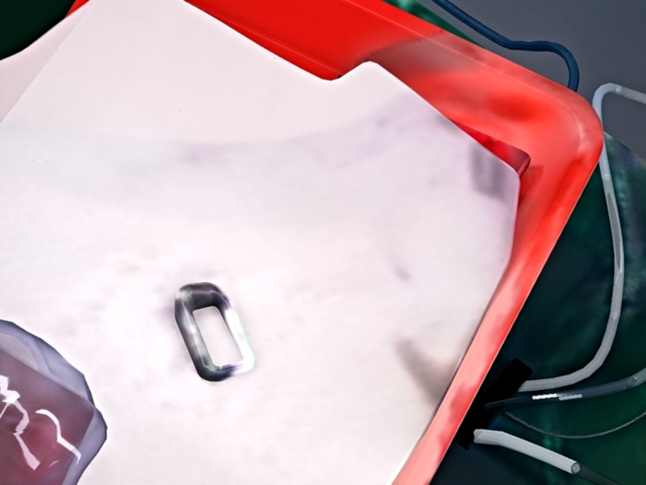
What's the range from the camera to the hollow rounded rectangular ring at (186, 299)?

95.4 centimeters

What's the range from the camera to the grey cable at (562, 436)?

104.8 centimeters

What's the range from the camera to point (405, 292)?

97.3 centimeters

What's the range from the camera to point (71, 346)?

95.6 centimeters

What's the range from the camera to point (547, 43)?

113.0 centimeters

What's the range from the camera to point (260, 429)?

94.6 centimeters

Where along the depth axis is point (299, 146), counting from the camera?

99.2 centimeters

